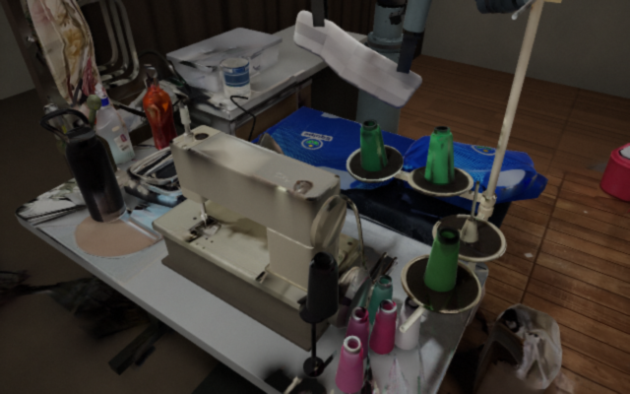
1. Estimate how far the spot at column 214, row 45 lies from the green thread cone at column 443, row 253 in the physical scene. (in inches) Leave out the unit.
49.4
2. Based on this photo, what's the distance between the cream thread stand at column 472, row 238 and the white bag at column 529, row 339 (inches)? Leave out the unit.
28.9
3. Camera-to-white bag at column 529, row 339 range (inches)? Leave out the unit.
49.6
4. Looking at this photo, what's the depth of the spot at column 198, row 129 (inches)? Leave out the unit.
30.3
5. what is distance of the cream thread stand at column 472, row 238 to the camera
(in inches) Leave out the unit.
28.5
